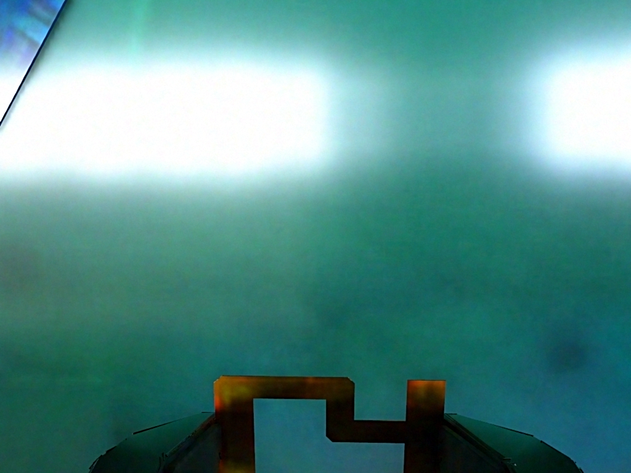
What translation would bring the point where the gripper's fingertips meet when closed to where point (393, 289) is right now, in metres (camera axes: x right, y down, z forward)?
(0.014, -0.019, 0.032)

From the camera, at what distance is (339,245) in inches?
4.81

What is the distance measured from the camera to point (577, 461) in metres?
0.131

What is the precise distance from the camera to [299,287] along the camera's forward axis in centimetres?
12.5

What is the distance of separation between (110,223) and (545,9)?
0.096 metres

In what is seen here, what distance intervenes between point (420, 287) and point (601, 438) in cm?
5.4

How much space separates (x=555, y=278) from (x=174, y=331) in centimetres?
8.3

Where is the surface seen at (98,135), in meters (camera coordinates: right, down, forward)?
(-0.045, -0.021, 0.120)

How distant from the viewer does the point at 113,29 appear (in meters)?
0.114

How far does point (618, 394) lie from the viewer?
0.127 m

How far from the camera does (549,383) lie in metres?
0.127

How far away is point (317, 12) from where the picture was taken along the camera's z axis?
111 mm

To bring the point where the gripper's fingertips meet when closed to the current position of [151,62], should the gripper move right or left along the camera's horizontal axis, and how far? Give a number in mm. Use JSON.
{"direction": "left", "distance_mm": 35}

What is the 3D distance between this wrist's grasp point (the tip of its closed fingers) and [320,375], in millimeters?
38

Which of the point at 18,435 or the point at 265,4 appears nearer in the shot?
the point at 265,4

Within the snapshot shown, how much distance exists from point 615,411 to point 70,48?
13.8 cm

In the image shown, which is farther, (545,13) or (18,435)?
(18,435)

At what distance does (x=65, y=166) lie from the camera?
0.400ft

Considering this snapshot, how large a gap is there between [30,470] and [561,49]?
0.151 metres

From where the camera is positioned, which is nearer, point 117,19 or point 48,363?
point 117,19

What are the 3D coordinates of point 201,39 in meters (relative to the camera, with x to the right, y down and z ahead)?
(-0.022, -0.038, 0.113)

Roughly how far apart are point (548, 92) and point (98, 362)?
0.112 m

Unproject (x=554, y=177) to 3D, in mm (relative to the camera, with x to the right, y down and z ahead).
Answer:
(47, -12, 116)

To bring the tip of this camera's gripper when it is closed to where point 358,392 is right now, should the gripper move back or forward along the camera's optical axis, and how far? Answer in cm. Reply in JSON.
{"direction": "forward", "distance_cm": 3.9}

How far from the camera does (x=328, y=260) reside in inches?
4.85
